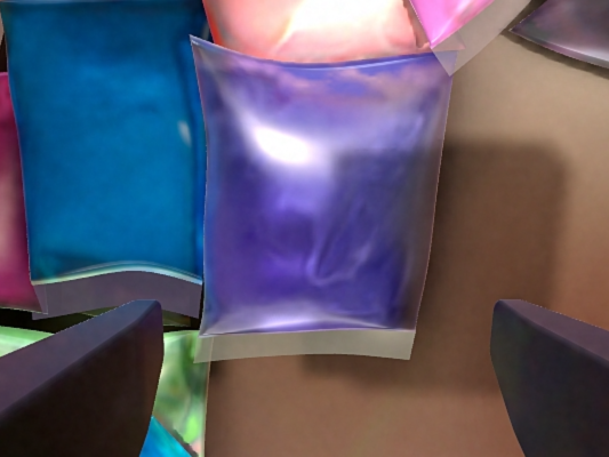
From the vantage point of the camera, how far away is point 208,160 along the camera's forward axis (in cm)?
13.6

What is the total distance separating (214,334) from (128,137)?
0.165ft

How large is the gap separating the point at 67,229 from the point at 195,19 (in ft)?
0.189

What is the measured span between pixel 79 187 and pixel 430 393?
4.12 inches

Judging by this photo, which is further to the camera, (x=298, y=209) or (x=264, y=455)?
(x=264, y=455)

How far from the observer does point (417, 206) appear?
14.8cm

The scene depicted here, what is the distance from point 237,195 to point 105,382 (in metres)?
0.063

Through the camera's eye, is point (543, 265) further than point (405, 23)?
Yes

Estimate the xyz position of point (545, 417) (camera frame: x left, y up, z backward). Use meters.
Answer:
(-0.032, -0.025, -0.088)

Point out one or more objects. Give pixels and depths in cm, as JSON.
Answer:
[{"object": "small purple bag", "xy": [371, 144], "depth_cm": 13.9}]

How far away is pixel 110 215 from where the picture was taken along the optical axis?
153 millimetres

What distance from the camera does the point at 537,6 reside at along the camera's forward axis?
0.145m

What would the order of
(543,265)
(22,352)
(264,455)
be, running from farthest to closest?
(264,455), (543,265), (22,352)

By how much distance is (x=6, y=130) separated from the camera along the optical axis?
0.509ft

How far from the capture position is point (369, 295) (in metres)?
0.152

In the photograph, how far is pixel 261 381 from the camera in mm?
180

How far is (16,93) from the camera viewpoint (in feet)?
0.494

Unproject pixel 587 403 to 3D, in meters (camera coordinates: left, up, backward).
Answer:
(-0.034, -0.021, -0.078)
